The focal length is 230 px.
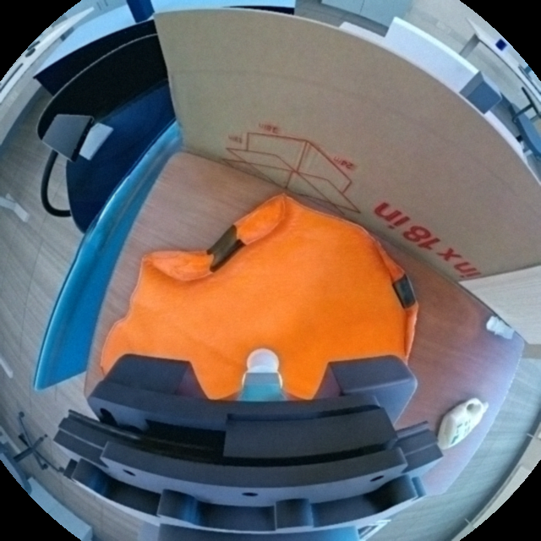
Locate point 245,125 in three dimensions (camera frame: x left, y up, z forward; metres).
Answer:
(0.020, 0.118, 0.159)

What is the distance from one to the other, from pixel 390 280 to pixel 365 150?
0.13 meters

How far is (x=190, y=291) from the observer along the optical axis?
0.20 meters

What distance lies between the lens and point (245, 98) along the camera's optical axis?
13.0 cm

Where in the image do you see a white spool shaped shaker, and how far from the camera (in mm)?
(265, 359), 176 mm

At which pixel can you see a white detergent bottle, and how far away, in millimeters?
(454, 423), 174 millimeters

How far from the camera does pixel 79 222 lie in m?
0.42

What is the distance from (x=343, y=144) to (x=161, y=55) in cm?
61.7

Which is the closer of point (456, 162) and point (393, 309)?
point (456, 162)

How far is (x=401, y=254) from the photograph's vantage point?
217mm

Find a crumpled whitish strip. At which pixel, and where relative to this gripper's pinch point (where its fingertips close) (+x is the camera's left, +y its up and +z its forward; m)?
[505, 329], offset (-0.375, -0.006, 0.066)

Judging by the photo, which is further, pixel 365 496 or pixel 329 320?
pixel 329 320

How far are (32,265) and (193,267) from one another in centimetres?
171.8

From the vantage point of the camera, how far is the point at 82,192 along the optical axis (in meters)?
0.42

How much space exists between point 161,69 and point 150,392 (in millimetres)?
725

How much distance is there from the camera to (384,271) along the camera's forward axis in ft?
0.70

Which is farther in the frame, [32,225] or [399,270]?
[32,225]

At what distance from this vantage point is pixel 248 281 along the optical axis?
20.7cm

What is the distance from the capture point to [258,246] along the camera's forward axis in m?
0.21

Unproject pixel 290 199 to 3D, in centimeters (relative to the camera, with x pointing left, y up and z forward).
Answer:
(-1.9, 6.9, 21.2)
